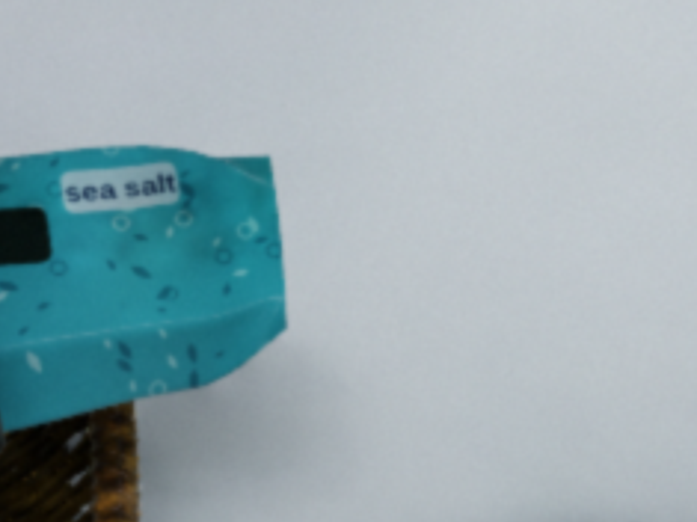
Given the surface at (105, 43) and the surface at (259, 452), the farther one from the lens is the surface at (105, 43).
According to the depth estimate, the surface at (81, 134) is fifty-six centimetres from the camera.
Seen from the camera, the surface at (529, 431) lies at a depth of fifty-two centimetres.
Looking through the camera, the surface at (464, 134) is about fifty-eight centimetres away.
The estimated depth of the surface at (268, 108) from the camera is fifty-eight centimetres.
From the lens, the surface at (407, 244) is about fifty-five centimetres away.
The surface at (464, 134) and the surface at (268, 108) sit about six centimetres from each other.
